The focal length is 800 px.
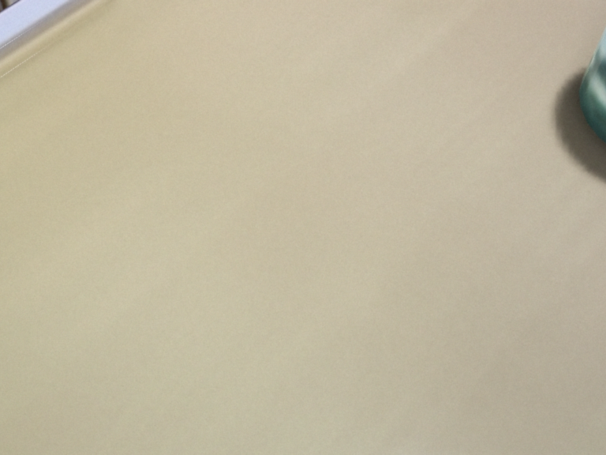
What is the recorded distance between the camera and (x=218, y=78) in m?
0.28

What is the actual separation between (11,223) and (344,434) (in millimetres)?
122

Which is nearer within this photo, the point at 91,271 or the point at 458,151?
the point at 91,271

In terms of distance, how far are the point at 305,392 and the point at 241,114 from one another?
101mm

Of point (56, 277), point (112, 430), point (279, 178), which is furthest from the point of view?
point (279, 178)

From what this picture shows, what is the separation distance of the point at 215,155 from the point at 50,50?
7.7 cm

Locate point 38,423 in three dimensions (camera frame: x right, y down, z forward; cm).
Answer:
(-7.2, 5.3, 21.6)

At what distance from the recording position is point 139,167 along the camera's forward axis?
0.26 m

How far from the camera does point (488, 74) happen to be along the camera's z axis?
0.29 m

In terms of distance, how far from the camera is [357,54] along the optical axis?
0.951 ft

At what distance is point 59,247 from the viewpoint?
0.804ft

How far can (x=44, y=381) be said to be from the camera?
22.3cm

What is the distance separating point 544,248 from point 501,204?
0.02 m

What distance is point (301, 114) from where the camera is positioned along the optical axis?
0.28 meters

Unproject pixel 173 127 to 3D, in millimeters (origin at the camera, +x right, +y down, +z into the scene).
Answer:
(-44, -34, 271)

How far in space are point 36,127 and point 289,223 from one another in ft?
0.31

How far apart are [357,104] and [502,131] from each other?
1.95 inches

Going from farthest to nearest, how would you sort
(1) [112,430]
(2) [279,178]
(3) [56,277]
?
(2) [279,178]
(3) [56,277]
(1) [112,430]

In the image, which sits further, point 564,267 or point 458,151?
point 458,151

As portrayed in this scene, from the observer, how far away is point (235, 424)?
218mm

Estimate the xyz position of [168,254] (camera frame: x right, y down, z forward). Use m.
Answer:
(-0.041, 0.008, 0.245)

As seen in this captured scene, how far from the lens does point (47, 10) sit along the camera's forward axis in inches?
11.31
